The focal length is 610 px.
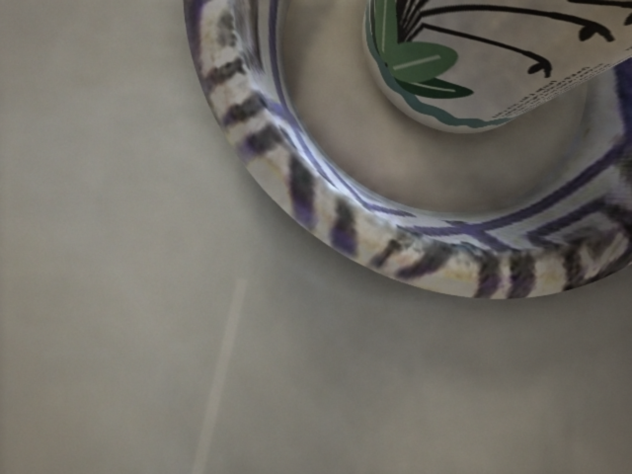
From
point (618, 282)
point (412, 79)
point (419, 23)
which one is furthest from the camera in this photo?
point (618, 282)

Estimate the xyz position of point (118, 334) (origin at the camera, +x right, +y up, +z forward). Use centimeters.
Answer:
(-5.2, -2.6, 16.2)

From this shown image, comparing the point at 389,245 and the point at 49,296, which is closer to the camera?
the point at 389,245

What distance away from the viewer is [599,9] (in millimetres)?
101

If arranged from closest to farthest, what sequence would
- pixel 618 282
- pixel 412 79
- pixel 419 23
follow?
pixel 419 23 → pixel 412 79 → pixel 618 282

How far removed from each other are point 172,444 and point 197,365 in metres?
0.02

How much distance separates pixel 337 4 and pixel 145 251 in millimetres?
94

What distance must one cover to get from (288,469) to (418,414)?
0.04 m

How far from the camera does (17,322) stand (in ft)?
0.52

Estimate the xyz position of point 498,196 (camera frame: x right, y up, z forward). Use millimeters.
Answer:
(55, 12, 185)

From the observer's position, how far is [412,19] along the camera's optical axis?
5.44 inches

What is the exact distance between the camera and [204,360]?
0.540 feet

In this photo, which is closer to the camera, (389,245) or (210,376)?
(389,245)

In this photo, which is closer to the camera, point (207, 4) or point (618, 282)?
point (207, 4)

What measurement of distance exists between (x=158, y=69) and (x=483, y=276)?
10.7cm

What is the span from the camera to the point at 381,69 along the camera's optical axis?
174mm

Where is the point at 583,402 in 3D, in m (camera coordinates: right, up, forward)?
(0.078, -0.048, 0.179)

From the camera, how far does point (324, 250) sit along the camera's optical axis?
17.5cm

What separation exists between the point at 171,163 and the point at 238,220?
25 millimetres

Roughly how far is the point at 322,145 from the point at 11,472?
11.8cm

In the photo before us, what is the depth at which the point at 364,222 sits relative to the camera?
0.461ft

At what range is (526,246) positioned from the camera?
0.488 ft

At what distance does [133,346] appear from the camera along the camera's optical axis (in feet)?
0.53
